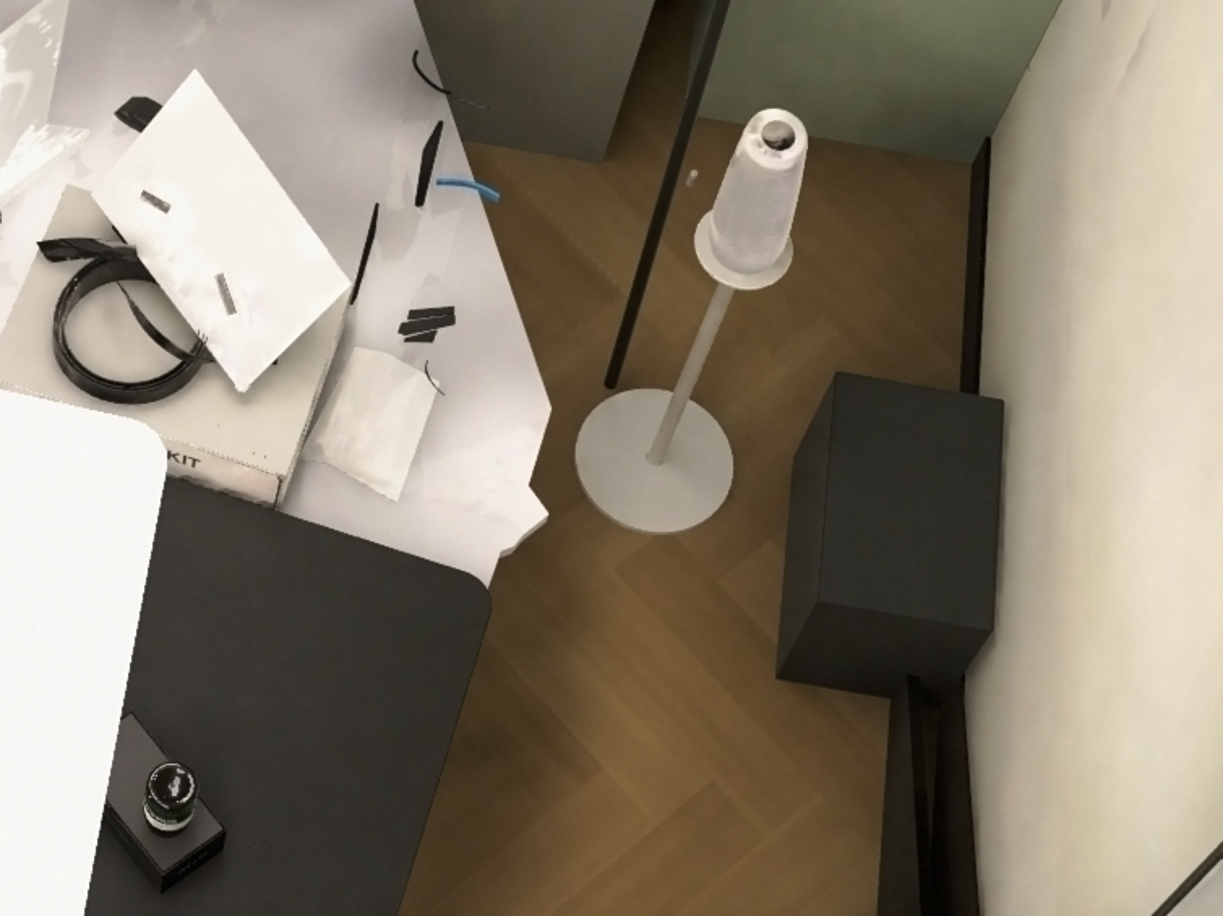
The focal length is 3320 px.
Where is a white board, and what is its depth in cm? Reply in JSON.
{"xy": [265, 260], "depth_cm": 439.3}
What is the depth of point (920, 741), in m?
5.047
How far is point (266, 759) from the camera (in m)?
4.298
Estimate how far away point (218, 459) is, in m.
4.422
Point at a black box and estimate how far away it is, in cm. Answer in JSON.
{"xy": [214, 847], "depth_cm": 419.1}
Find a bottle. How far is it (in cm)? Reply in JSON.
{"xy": [174, 813], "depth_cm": 405.7}
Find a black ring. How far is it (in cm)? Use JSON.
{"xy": [99, 269], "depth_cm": 446.6}
